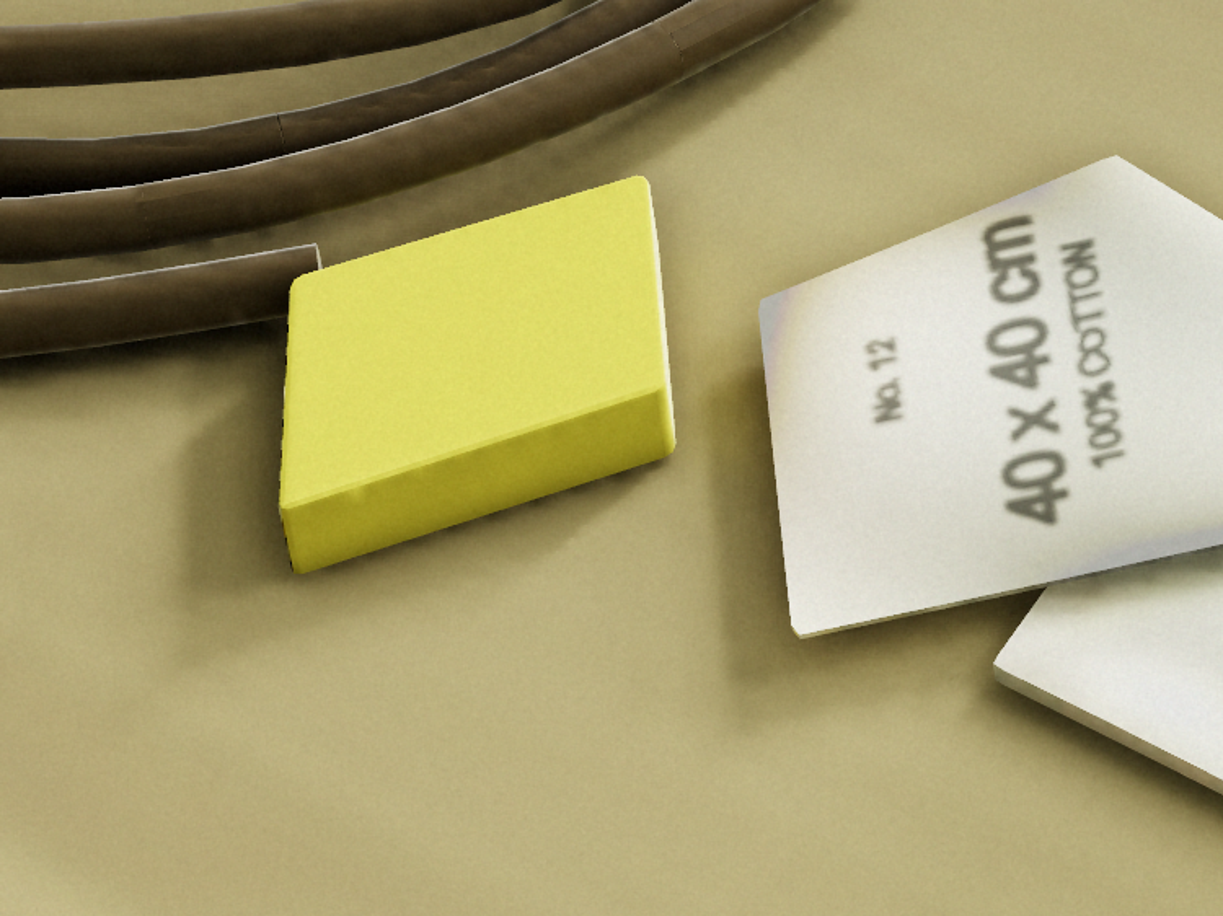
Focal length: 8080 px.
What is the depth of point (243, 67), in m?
0.726
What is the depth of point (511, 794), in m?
0.682
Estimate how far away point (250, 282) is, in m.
0.713
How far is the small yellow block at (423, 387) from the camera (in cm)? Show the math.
Real size ≈ 3.5 cm
Endpoints: (282, 430), (665, 316)
Apparent size = √((665 − 282)² + (430 − 316)²) = 400 px
Depth = focal length × real size ÷ apparent size = 8080 × 3.5 ÷ 400 = 70.7 cm
